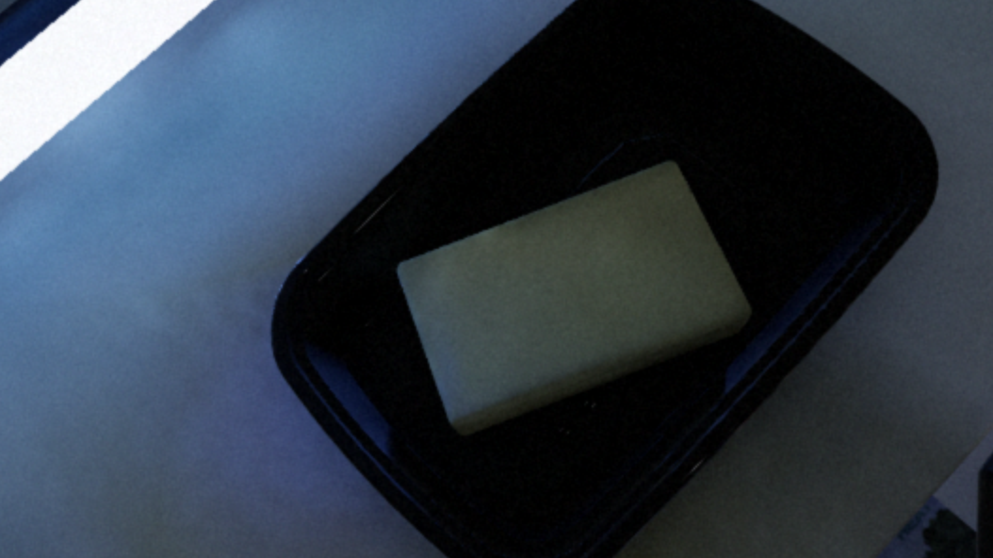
**how long is the thing, the pale yellow sponge near x=577, y=310
(in centimetres)**
11.3 cm

**Estimate the pale yellow sponge near x=577, y=310's real width, not how big it looks in the image. (in centimetres)**
6.9 cm

**depth from camera for the pale yellow sponge near x=577, y=310
(in centimetres)**
29.2 cm

